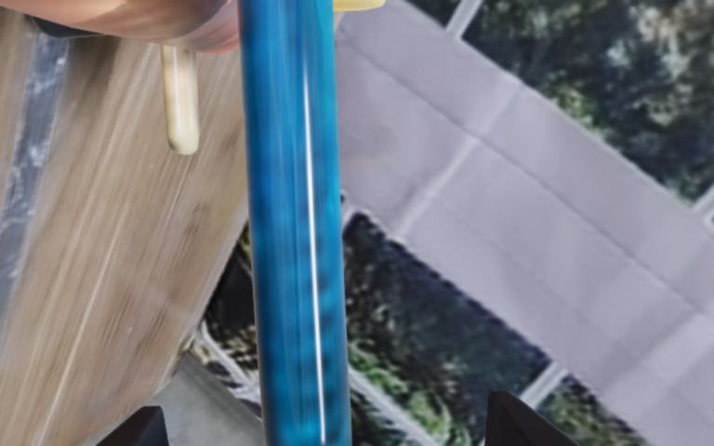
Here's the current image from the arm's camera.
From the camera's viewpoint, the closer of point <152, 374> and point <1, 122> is point <1, 122>.
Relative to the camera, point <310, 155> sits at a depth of 0.111 m.
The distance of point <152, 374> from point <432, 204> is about 0.346 m.
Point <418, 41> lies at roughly 0.522 m from the camera.
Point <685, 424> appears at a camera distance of 0.501 m.
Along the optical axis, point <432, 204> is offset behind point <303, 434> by 0.434 m.
